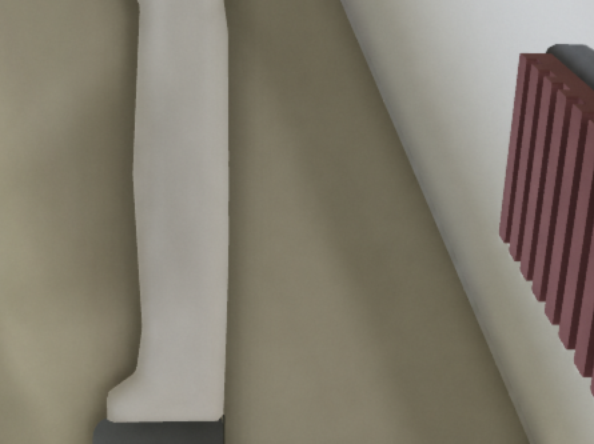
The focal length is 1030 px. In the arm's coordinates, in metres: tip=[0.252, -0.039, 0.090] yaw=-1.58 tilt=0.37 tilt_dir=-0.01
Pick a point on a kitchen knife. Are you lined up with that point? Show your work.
Kitchen knife: pixel (174, 407)
Where the gripper would land: (217, 143)
Gap right in the image ≈ -0.009 m
Gap up in the image ≈ -0.064 m
Image right, in the arm's axes = (cos(yaw), sin(yaw)) = (cos(-1.58), sin(-1.58)) = (-0.009, -1.000)
Image up, in the arm's axes = (-sin(yaw), cos(yaw)) = (1.000, -0.009)
Move = gap right × image right + gap up × image up = -0.009 × (-0.009, -1.000) + (-0.064) × (1.000, -0.009) = (-0.064, 0.010) m
New position = tip + move = (0.252, -0.039) + (-0.064, 0.010) = (0.188, -0.029) m
Length of the move = √((-0.064)² + 0.010²) = 0.065 m
Lined up (within 0.02 m)? 0.065 ≥ 0.02, so no
